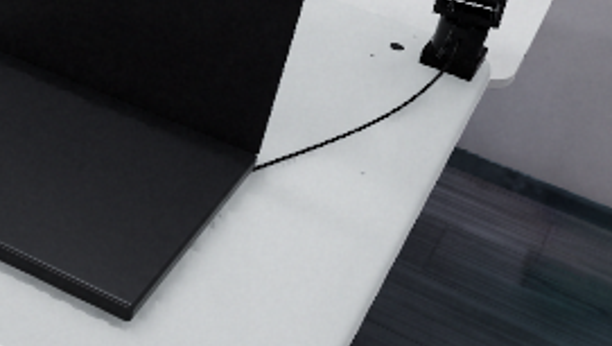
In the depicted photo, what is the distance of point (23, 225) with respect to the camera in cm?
86.1

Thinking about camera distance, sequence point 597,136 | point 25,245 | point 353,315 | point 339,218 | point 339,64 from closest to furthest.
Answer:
point 25,245 → point 353,315 → point 339,218 → point 339,64 → point 597,136

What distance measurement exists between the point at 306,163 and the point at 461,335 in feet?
3.385

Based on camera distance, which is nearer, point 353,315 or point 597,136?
point 353,315

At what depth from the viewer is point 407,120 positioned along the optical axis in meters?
1.152

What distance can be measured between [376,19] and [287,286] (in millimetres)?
540

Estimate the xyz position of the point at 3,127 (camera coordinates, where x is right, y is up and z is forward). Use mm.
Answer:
(-297, 44, 963)

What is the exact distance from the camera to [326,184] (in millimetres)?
1029

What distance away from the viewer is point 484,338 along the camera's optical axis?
1993mm

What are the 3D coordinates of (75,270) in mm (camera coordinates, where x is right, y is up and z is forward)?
(-193, -82, 832)

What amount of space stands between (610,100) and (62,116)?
4.913 ft

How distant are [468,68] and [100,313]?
1.977 ft

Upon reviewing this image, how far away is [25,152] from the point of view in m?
0.940

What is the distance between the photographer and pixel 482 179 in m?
2.414

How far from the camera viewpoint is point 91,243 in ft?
2.826

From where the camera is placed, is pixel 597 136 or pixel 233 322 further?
pixel 597 136

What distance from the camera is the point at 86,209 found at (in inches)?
35.22

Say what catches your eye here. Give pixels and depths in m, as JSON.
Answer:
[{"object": "laptop", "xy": [75, 89], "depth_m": 1.039}]
